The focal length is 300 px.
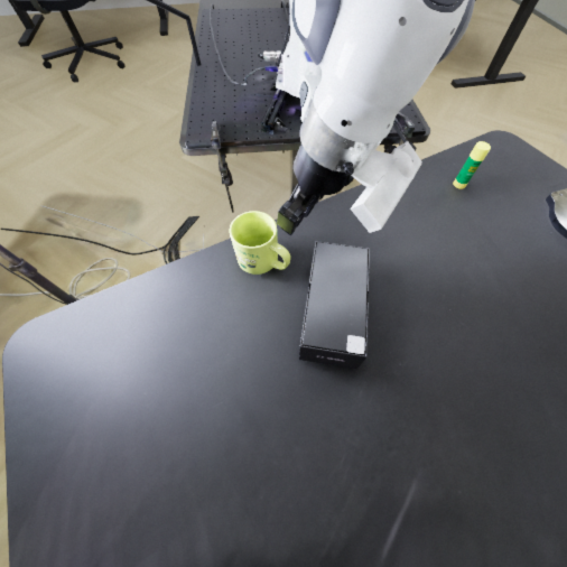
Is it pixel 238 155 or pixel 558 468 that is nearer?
pixel 558 468

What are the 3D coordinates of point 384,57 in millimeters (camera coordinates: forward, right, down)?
(210, 76, -170)

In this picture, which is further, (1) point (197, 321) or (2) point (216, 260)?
(2) point (216, 260)

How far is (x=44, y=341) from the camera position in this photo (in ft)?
1.83

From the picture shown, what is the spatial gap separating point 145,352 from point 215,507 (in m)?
0.26

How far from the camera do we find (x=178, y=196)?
1.71m

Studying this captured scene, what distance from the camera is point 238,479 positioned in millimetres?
456

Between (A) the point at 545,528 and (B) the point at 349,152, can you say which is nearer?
(B) the point at 349,152

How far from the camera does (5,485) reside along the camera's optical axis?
110.5 centimetres

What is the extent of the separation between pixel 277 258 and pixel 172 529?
1.434 ft

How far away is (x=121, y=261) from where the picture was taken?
1512 millimetres

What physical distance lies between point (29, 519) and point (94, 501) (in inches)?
3.19

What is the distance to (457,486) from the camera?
1.451 feet

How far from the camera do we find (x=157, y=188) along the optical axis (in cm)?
174.3

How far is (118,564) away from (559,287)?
843mm

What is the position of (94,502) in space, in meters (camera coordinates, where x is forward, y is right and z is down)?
(0.450, -0.255, 0.293)

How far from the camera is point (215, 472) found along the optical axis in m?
0.46
